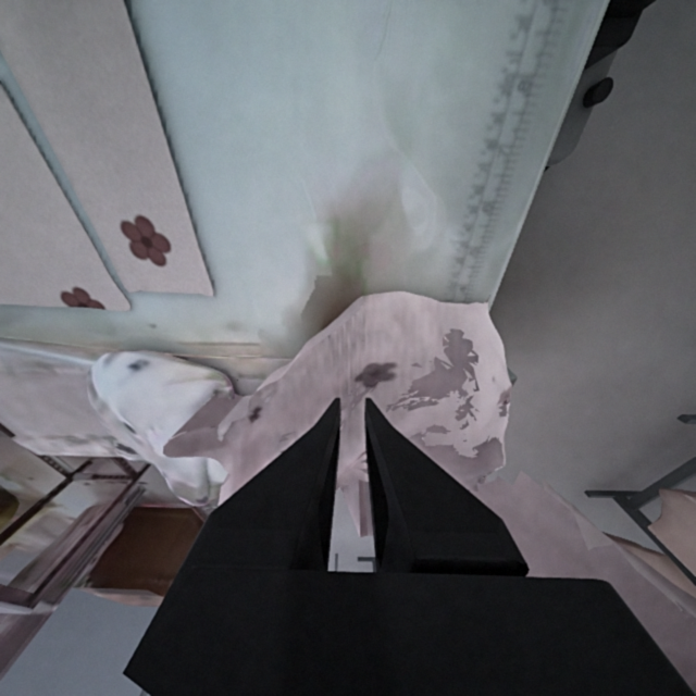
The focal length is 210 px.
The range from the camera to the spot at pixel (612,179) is 28.5 in.
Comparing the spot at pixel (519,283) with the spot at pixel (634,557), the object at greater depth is the spot at pixel (519,283).
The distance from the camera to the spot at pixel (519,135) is 4.4 in.
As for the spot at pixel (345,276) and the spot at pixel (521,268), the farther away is the spot at pixel (521,268).
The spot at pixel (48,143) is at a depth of 4.6 in.
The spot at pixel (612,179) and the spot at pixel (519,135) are 45.0 in apart.
